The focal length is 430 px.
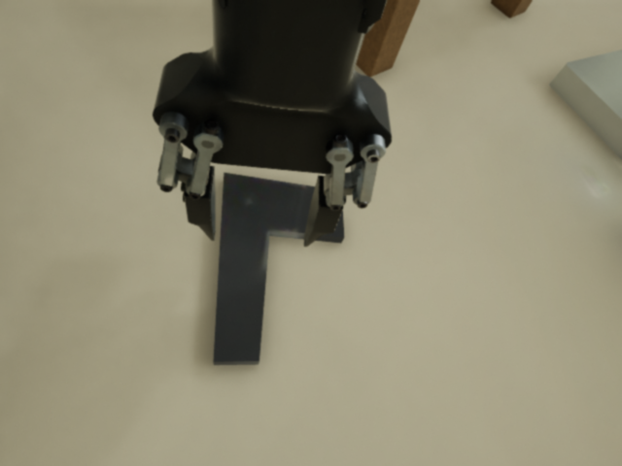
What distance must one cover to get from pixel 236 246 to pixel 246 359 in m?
0.083

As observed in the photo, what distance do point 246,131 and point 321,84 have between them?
1.73 inches

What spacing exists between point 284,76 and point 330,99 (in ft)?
0.071

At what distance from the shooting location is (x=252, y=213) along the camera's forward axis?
13.04 inches

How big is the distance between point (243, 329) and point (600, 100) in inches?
17.45

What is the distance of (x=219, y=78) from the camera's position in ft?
0.470

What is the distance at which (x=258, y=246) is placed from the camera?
0.318 m

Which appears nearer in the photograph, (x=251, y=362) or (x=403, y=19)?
(x=251, y=362)

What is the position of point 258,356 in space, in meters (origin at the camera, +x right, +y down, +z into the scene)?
(-0.035, 0.081, 0.279)

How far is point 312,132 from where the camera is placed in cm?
16.7

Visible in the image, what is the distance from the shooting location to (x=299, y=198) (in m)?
0.346

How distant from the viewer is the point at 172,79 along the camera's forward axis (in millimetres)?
158

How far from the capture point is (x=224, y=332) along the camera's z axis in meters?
0.283

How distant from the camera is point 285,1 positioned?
0.107 meters

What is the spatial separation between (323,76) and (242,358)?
7.92 inches

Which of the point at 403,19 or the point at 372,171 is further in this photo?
the point at 403,19

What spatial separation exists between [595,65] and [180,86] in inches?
20.23

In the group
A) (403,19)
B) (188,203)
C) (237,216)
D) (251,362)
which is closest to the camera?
(188,203)

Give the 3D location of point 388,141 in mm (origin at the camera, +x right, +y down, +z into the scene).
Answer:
(31, -37, 172)

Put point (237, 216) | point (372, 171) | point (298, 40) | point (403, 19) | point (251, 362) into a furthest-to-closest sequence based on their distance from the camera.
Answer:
1. point (403, 19)
2. point (237, 216)
3. point (251, 362)
4. point (372, 171)
5. point (298, 40)

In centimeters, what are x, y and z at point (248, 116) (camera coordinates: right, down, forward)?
(-2.3, -4.4, 15.9)

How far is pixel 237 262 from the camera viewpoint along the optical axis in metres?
0.309

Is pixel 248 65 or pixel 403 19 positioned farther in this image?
pixel 403 19
